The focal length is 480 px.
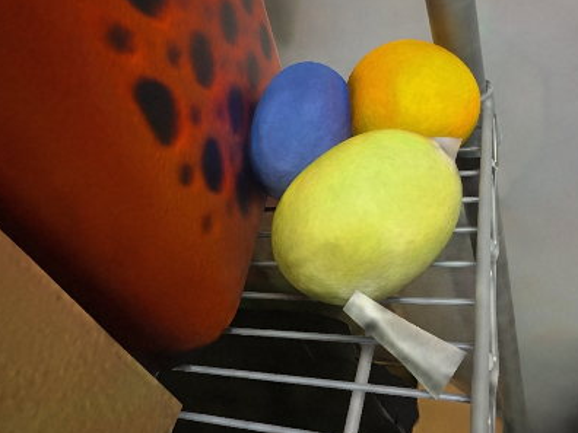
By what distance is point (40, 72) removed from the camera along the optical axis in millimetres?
121

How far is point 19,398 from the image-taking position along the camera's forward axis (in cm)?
13.8

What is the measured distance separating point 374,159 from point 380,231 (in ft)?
0.093

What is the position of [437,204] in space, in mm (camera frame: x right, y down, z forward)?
(56, -4, 178)

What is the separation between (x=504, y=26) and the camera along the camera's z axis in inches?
12.35

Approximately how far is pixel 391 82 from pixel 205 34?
0.090 meters

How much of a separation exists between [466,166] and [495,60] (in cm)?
9.2

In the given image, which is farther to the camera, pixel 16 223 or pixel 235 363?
pixel 235 363

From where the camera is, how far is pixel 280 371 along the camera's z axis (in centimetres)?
55.9

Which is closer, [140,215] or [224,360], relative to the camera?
[140,215]

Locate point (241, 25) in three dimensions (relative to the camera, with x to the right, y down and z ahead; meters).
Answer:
(-0.025, -0.100, 0.249)

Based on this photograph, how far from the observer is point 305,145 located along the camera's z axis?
0.766 ft

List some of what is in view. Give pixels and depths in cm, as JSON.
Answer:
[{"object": "pale yellow lemon", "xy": [355, 232], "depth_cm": 17.3}]

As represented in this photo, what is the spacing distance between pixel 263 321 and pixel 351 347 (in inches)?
4.62

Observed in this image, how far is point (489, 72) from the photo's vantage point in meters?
0.339

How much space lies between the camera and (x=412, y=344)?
166 mm

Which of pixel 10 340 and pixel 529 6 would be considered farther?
pixel 529 6

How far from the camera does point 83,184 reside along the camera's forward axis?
5.59 inches
